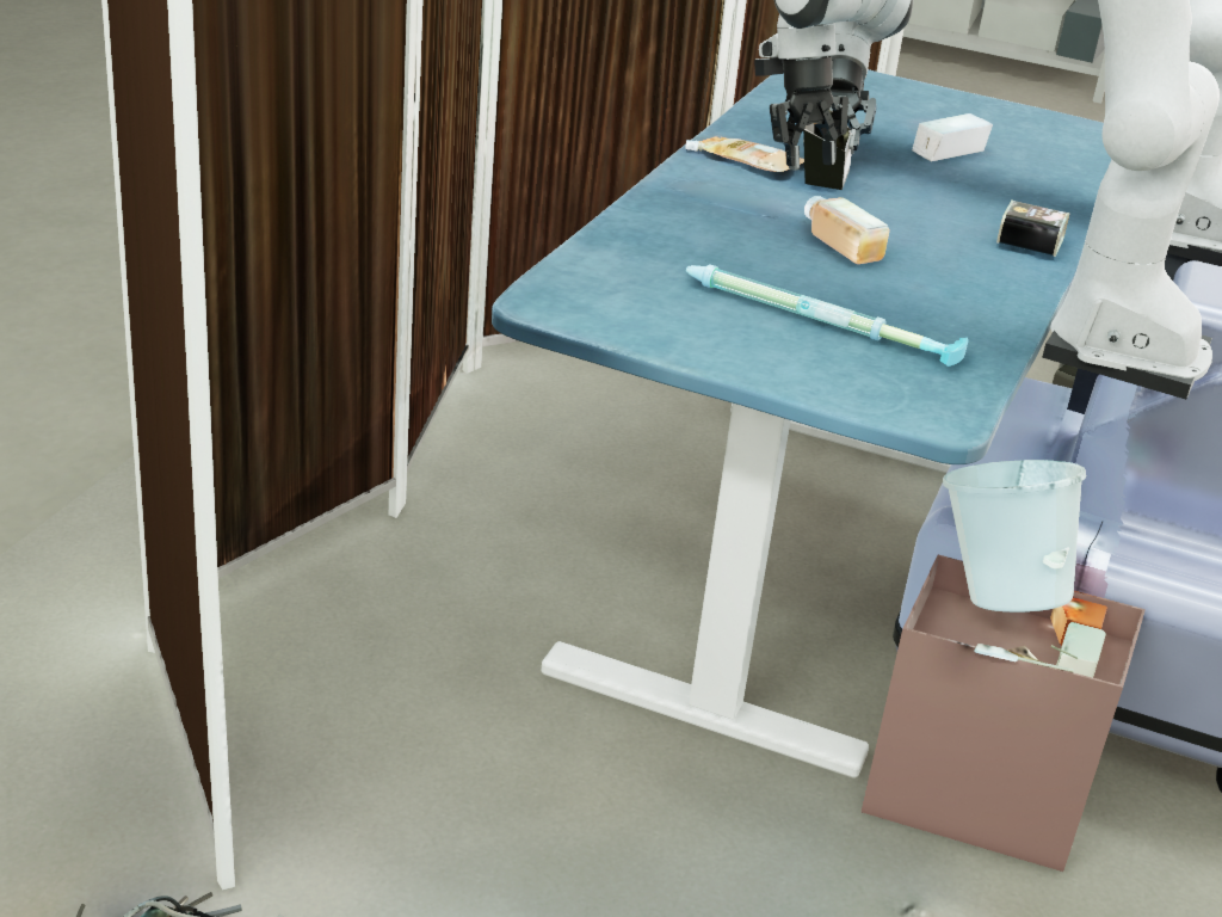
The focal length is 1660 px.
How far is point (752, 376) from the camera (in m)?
2.214
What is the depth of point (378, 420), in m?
3.007
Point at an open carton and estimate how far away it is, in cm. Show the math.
Location: (989, 776)
Opposite edges: (891, 679), (1106, 741)
Apparent size = √((1106 − 891)² + (741 − 679)²) = 224 px
Physical size ≈ 31.3 cm
Distance = focal length × physical size / apparent size = 1660 × 31.3 / 224 = 232.0 cm
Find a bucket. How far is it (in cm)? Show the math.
Location: (1012, 528)
Opposite edges: (958, 535), (1077, 535)
Apparent size = 1077 − 958 = 119 px
Physical size ≈ 16.9 cm
Distance = focal length × physical size / apparent size = 1660 × 16.9 / 119 = 235.7 cm
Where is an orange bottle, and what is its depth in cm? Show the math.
Location: (870, 244)
Opposite edges: (811, 206), (885, 252)
Apparent size = √((885 − 811)² + (252 − 206)²) = 87 px
Physical size ≈ 14.2 cm
Distance = focal length × physical size / apparent size = 1660 × 14.2 / 87 = 270.9 cm
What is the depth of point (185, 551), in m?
2.206
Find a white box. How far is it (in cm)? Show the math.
Location: (954, 133)
Opposite edges: (913, 144), (991, 129)
Apparent size = √((991 − 913)² + (144 − 129)²) = 79 px
Physical size ≈ 15.0 cm
Distance = focal length × physical size / apparent size = 1660 × 15.0 / 79 = 315.2 cm
